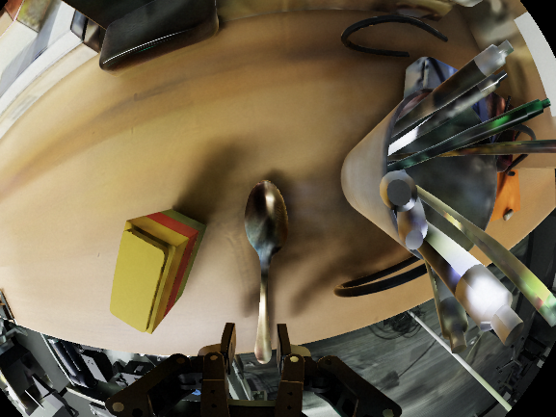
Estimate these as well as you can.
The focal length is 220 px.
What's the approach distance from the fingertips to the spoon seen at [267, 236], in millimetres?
approximately 11 mm
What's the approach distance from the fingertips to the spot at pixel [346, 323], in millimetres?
approximately 14 mm
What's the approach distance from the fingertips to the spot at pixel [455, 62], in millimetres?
approximately 8 mm
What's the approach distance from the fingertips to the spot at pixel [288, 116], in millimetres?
approximately 13 mm
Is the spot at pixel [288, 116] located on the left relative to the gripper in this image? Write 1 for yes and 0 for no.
0
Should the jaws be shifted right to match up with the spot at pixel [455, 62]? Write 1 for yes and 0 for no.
1
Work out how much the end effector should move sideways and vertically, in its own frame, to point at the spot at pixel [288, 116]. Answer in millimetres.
24 mm to the right, 161 mm up
